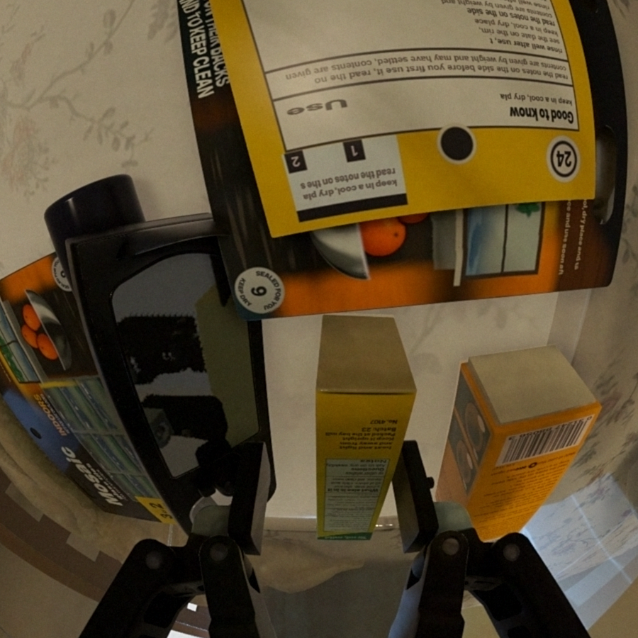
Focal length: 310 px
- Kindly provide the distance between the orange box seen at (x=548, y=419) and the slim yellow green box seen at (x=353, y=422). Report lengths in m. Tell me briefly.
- approx 0.069 m
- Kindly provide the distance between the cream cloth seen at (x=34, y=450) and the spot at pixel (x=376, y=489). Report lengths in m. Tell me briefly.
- approx 0.230 m
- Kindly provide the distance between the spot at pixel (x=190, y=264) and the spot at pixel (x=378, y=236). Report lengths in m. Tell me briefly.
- approx 0.052 m
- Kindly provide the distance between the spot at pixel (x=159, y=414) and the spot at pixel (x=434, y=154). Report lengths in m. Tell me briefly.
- approx 0.102 m
